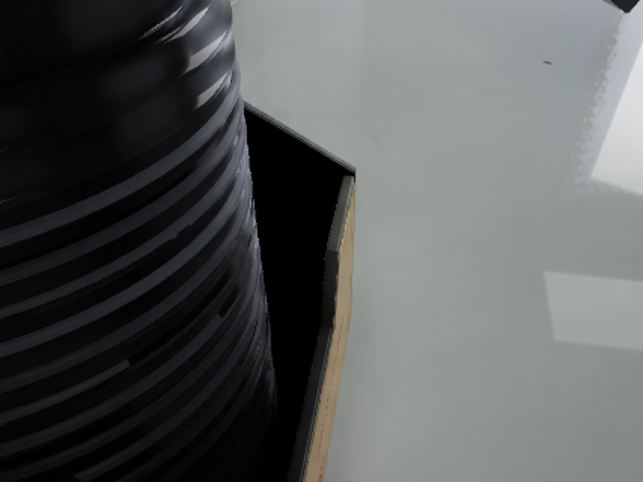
<question>is the spot at (23, 253) further away than 40 mm from cam</question>
<answer>yes</answer>
<question>Which sits closer to the camera, the spot at (191, 61) or the spot at (300, 157), in this frame?</question>
<answer>spot at (191, 61)</answer>
<question>The spot at (195, 360) or the spot at (264, 152): which one is nearer the camera?</question>
<answer>spot at (195, 360)</answer>
<question>Which sits closer to the camera, the spot at (35, 314) or the spot at (195, 413), in this frame?</question>
<answer>spot at (35, 314)</answer>
<question>Could you tell me how far apart the spot at (195, 360) and the spot at (191, 61) really are in millimeters? Digits only.</question>
<answer>47</answer>
<question>how far is the spot at (264, 152) from the spot at (23, 253) in real life
I need it in millimeters. Digits only.</question>
<answer>90</answer>
<question>Measure the straight-line distance from the spot at (300, 157) to the spot at (35, 314). I need it in millimeters. Digits only.</question>
<answer>91</answer>
